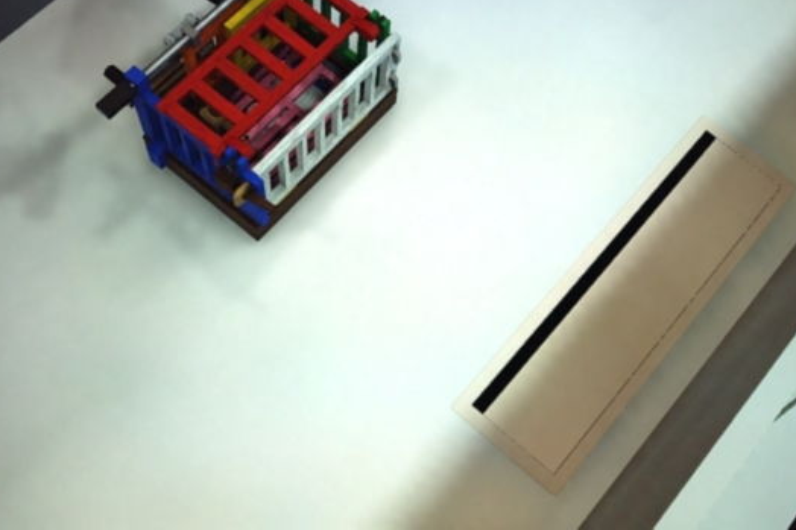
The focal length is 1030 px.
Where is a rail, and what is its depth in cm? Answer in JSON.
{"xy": [122, 99], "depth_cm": 83.9}
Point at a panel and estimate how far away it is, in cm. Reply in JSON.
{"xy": [295, 135], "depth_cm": 85.9}
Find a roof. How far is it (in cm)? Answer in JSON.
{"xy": [202, 91], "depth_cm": 85.8}
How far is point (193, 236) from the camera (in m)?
0.94
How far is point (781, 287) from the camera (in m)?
0.82
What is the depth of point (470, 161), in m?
1.00
